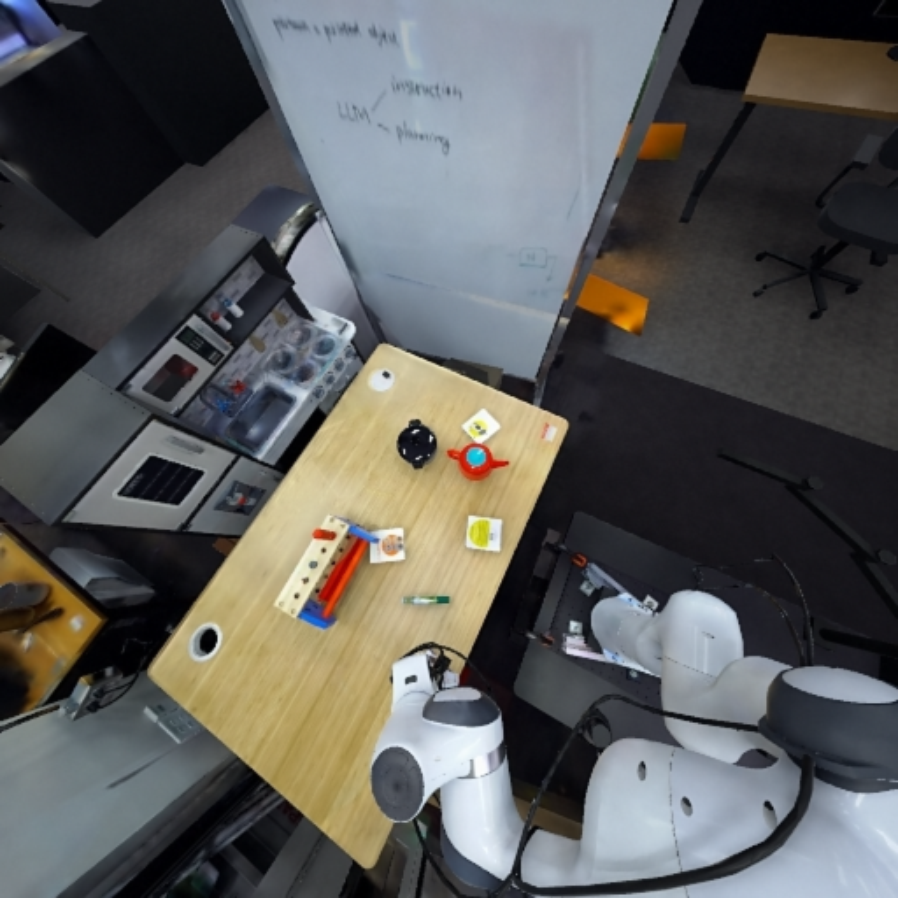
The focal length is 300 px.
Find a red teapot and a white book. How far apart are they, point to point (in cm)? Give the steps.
Red teapot: at (476, 470), depth ~ 85.1 cm
White book: at (486, 527), depth ~ 86.3 cm
Offset across the image ~ 16.8 cm
Depth offset = 86.3 - 85.1 = 1.2 cm
Straight-line distance = sqrt(offset across the image**2 + depth offset**2) = sqrt(16.8**2 + 1.2**2) = 16.8 cm
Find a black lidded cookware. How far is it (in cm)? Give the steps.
Position in the image: (411, 437)
Opposite edges: (398, 443), (436, 443)
Size in the image = 436 - 398 = 38 px
Actual size ~ 11.7 cm
Distance = focal length * actual size / size in the image = 300 * 11.7 / 38 = 92.4 cm
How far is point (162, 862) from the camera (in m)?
0.68
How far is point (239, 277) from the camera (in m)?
1.01
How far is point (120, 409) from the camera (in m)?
0.72
